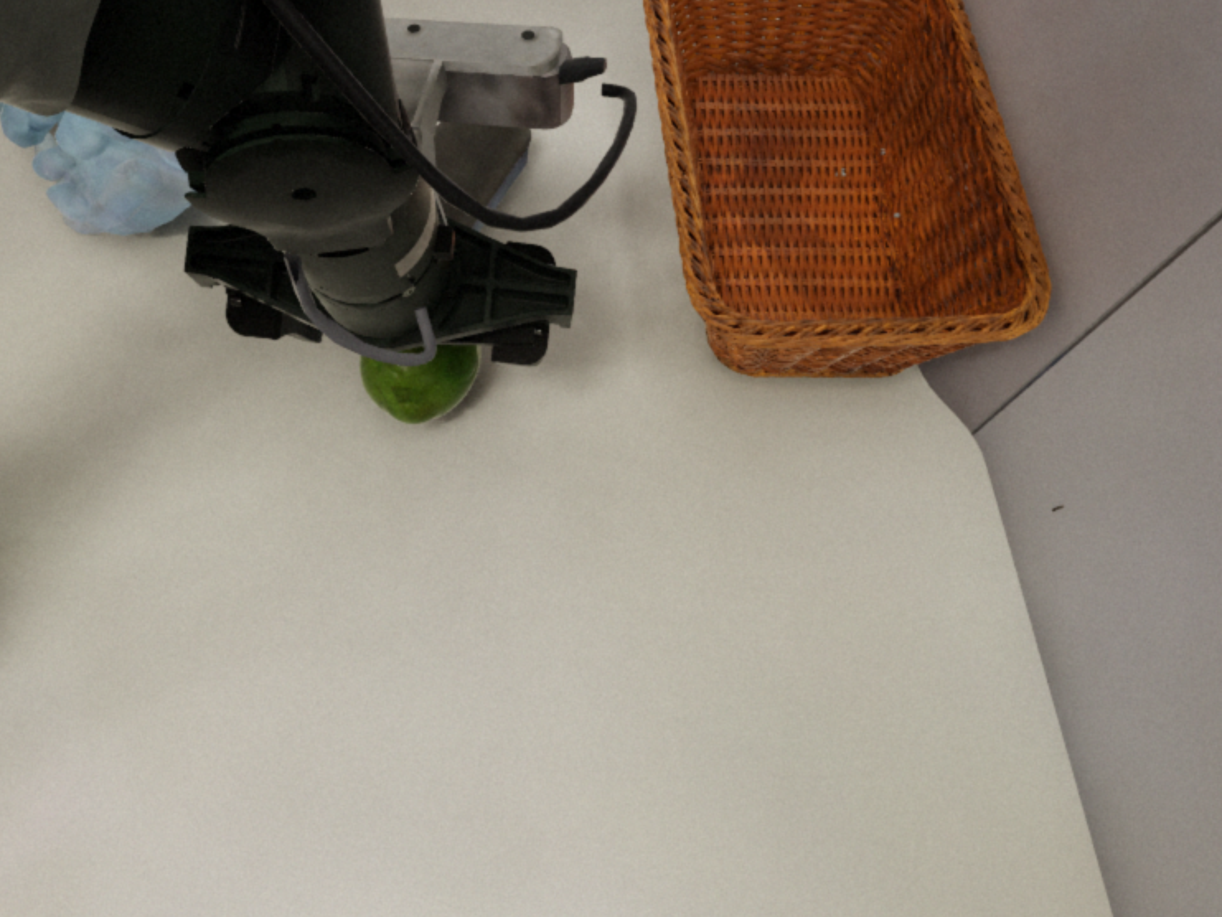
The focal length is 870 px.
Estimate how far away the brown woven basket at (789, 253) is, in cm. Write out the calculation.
Physical size ≈ 19.2 cm
Edge pixels: (668, 169), (1002, 117)
Size in the image = √((1002 − 668)² + (169 − 117)²) = 338 px
Depth = focal length × physical size ÷ size in the image = 870 × 19.2 ÷ 338 = 49.4 cm
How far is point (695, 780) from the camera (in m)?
0.45
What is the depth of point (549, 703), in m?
0.46
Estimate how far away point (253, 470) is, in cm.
48.8
